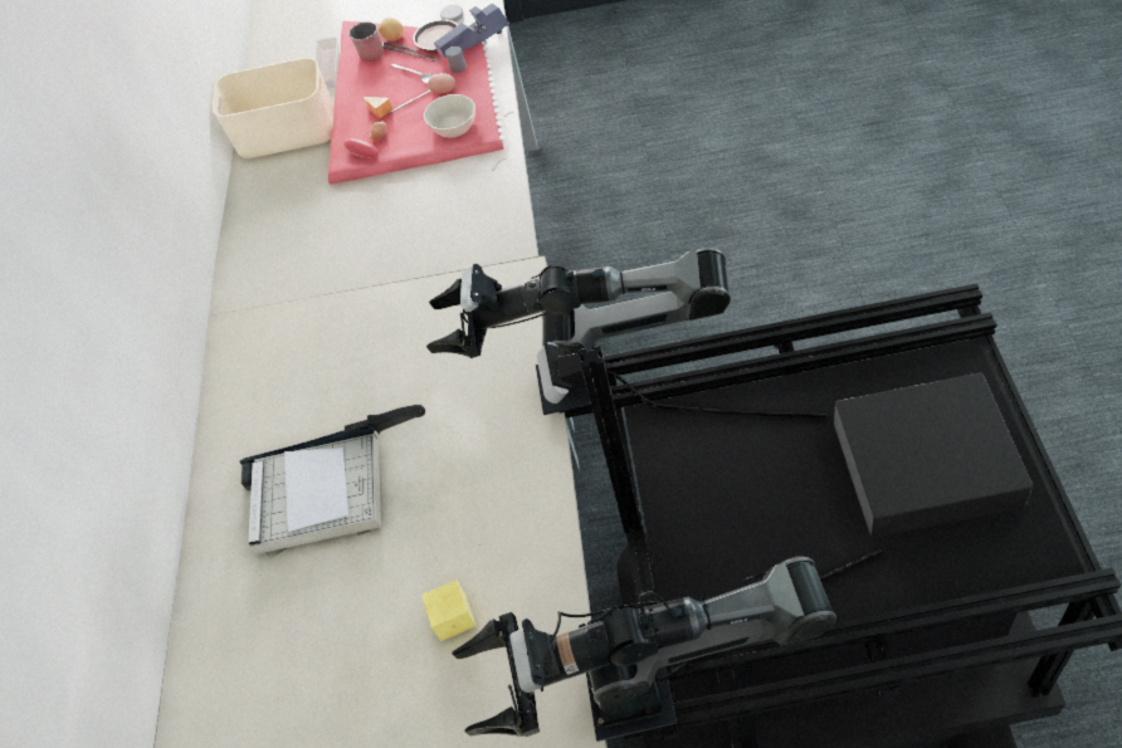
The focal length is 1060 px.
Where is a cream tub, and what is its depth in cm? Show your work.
Pixel: (282, 111)
Opposite edges: (218, 120), (329, 96)
Span in the image = √((329 − 218)² + (120 − 96)²) = 114 px
Real span ≈ 25.1 cm
Depth = focal length × real span / span in the image = 1060 × 25.1 / 114 = 233.4 cm
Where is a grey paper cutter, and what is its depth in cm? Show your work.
Pixel: (269, 479)
Opposite edges: (250, 510), (379, 481)
Span in the image = √((379 − 250)² + (510 − 481)²) = 132 px
Real span ≈ 22.6 cm
Depth = focal length × real span / span in the image = 1060 × 22.6 / 132 = 181.5 cm
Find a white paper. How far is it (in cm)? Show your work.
Pixel: (313, 498)
Opposite edges: (287, 491), (345, 487)
Span in the image = √((345 − 287)² + (491 − 487)²) = 58 px
Real span ≈ 10.6 cm
Depth = focal length × real span / span in the image = 1060 × 10.6 / 58 = 193.7 cm
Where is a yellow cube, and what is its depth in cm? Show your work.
Pixel: (453, 610)
Opposite edges: (438, 587), (458, 633)
Span in the image = √((458 − 438)² + (633 − 587)²) = 50 px
Real span ≈ 8.1 cm
Depth = focal length × real span / span in the image = 1060 × 8.1 / 50 = 171.7 cm
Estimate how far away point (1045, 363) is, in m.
2.785
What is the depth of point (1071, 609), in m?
1.757
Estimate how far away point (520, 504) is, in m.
1.844
